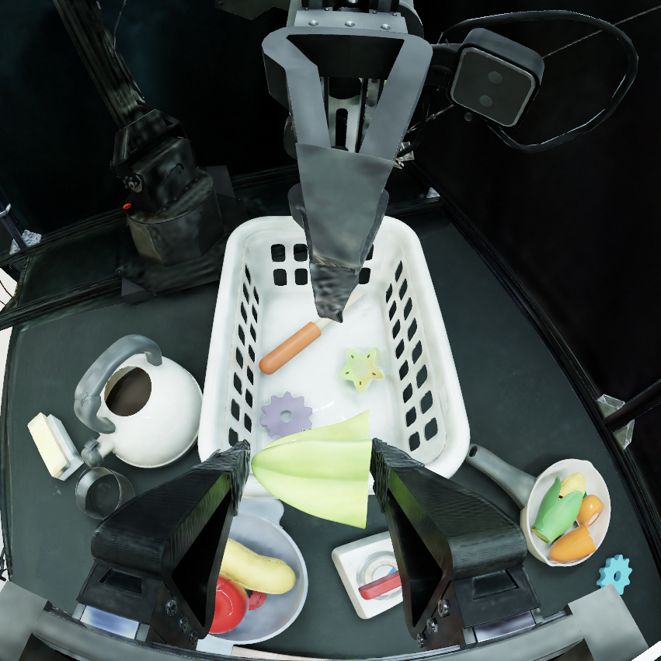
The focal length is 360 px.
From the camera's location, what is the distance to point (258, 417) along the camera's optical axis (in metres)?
0.353

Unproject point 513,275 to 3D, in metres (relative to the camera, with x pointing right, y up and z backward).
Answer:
(0.264, 0.076, -0.464)

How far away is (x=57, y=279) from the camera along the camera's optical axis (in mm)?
451

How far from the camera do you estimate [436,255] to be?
0.502 metres

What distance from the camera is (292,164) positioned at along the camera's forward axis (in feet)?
1.962

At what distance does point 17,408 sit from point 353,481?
0.469 meters

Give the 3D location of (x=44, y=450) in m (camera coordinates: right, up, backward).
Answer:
(-0.304, -0.137, -0.281)

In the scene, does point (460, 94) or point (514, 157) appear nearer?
point (460, 94)

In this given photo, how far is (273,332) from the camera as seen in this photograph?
16.27 inches

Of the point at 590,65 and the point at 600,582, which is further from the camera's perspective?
the point at 600,582

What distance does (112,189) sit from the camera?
506mm

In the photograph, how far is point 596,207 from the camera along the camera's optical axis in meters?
0.303

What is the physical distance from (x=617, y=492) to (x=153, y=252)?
666 mm

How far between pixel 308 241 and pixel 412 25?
11.3 cm

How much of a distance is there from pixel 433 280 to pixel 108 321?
1.470 feet

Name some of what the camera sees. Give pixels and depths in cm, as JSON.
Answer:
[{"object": "green toy food", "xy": [298, 469], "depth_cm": 12.5}, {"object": "white kettle", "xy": [110, 400], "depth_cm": 35.0}, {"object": "cream rectangular slab", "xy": [38, 426], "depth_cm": 29.4}]

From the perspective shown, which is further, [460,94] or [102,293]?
[102,293]

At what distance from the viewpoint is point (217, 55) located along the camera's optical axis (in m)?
0.405
